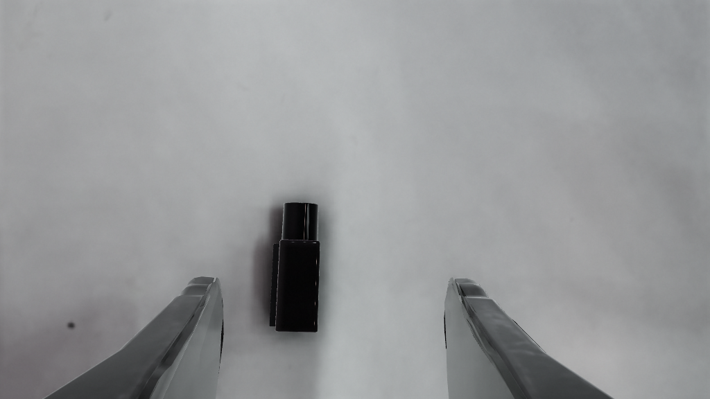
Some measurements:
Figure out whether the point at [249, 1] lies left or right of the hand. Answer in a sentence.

It's left for the point at [249, 1].

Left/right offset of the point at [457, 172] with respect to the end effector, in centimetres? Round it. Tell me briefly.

Probably 3 cm to the right.

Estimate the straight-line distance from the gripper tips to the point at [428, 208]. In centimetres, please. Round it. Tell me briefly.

About 7 cm straight-line.

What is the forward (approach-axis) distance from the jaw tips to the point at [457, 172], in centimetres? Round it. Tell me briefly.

The point at [457, 172]: 6 cm.

